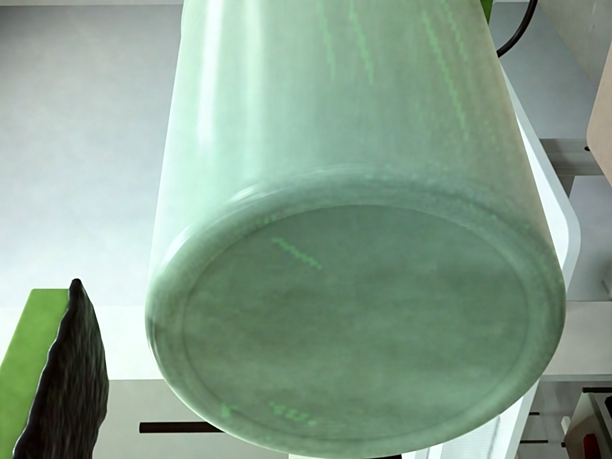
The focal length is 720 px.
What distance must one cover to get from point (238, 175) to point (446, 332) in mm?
42

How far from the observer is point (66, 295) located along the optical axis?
10.4cm

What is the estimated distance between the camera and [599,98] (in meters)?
0.82

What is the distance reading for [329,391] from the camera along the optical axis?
0.12m

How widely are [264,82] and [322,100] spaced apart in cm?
1.3

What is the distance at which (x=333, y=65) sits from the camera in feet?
0.37

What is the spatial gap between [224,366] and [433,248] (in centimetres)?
4.1

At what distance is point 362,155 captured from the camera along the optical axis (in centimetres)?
9.5

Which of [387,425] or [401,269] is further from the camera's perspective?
[387,425]

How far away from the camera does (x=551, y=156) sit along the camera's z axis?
1150 mm

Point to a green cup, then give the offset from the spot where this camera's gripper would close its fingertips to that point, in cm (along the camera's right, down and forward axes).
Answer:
(325, 236), offset (-0.7, -0.7, -2.2)

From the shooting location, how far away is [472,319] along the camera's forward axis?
0.11 metres

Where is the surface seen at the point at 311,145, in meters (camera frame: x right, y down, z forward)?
(0.001, -0.012, 0.098)

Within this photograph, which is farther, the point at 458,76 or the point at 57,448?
the point at 458,76

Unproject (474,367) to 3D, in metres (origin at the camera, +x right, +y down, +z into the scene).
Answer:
(0.028, 0.023, 0.119)

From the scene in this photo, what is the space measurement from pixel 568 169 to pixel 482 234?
113.6cm

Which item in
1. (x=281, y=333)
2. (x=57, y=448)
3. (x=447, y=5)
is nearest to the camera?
(x=57, y=448)

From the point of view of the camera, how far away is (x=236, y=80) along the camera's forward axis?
0.390 feet
